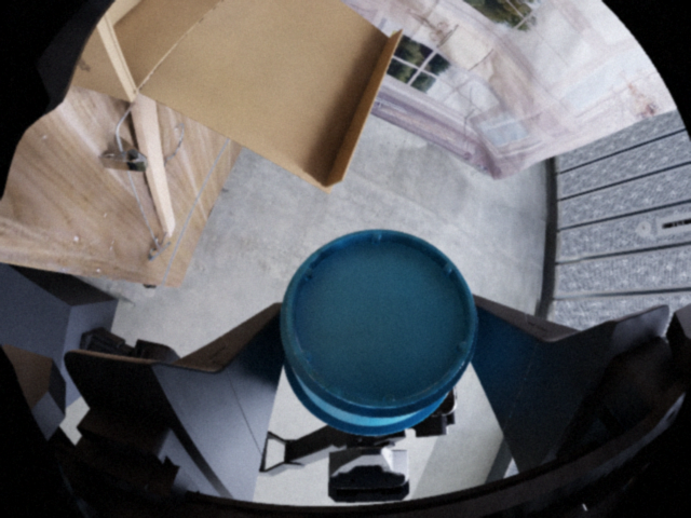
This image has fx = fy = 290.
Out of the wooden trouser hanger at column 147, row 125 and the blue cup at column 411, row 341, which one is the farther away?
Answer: My answer is the wooden trouser hanger.
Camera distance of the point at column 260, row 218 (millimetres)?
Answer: Depth: 879 millimetres.
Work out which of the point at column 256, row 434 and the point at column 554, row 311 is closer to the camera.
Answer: The point at column 256, row 434, by the look of it.
